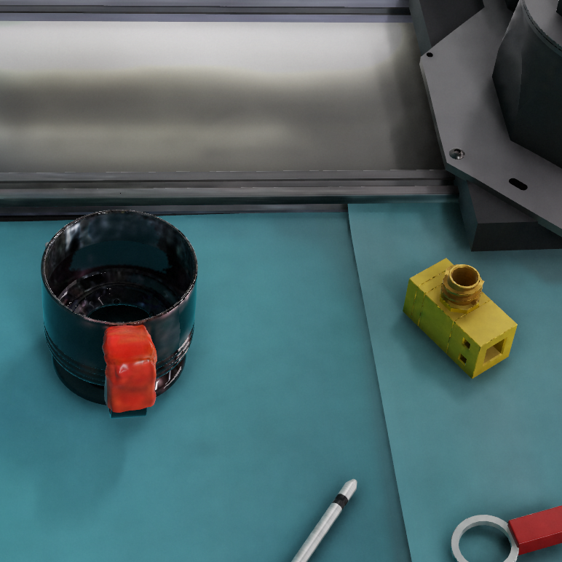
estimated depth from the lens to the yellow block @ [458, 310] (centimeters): 81
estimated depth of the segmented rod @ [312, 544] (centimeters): 74
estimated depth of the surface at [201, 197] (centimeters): 87
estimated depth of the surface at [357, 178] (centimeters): 89
